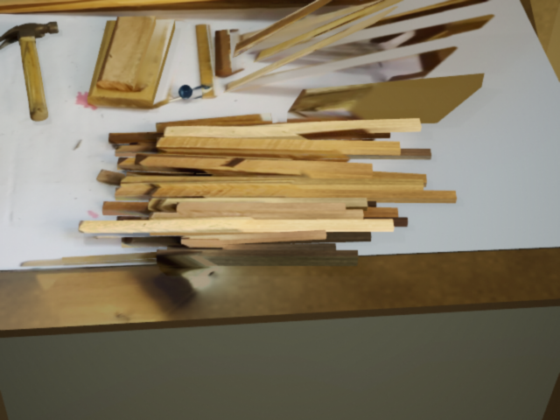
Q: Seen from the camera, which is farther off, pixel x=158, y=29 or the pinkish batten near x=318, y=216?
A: Pixel x=158, y=29.
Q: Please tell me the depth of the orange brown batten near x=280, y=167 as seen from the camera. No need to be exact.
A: 1.7 m.
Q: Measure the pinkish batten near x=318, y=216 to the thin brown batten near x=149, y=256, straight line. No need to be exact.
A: 0.3 m.
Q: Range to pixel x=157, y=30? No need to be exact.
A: 2.0 m.
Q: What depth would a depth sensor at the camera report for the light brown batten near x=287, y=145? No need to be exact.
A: 1.8 m.
